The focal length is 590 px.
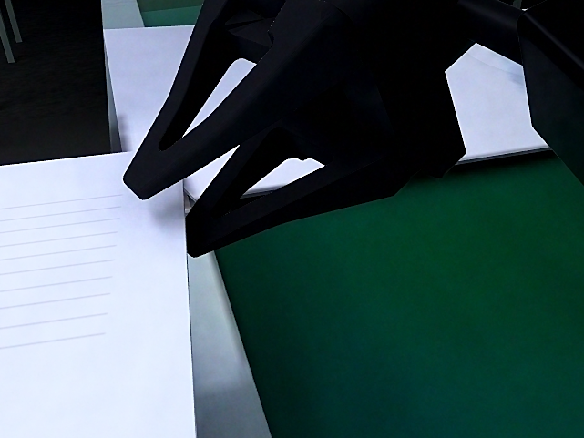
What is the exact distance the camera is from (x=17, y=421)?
0.126 m

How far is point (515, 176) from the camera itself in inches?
17.84

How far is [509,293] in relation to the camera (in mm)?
338

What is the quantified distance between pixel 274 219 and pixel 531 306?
7.61 inches

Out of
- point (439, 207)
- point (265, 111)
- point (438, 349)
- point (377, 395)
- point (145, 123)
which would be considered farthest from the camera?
point (145, 123)

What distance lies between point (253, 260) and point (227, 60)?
7.32 inches

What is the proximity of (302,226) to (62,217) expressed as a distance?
0.224 meters

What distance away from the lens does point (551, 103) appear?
0.513 feet

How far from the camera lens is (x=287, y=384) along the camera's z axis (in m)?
0.286

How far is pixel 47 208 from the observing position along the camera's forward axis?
202 millimetres

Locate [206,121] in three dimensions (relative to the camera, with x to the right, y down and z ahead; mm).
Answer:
(-26, -29, 179)

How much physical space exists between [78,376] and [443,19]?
15.3 centimetres

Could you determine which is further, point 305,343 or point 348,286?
point 348,286

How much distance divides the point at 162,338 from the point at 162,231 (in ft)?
0.162

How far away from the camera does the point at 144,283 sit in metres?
0.165

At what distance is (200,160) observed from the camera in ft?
0.582

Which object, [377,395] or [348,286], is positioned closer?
[377,395]

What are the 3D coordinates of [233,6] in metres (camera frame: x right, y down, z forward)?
(-0.019, -0.070, 0.198)

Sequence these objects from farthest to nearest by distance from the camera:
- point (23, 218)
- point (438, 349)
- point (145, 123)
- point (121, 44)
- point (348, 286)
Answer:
1. point (121, 44)
2. point (145, 123)
3. point (348, 286)
4. point (438, 349)
5. point (23, 218)

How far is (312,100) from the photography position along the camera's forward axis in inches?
9.11

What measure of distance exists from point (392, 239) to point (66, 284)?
25.6cm

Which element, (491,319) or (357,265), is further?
(357,265)

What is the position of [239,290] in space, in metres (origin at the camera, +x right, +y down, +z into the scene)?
(-0.031, 0.042, 0.348)
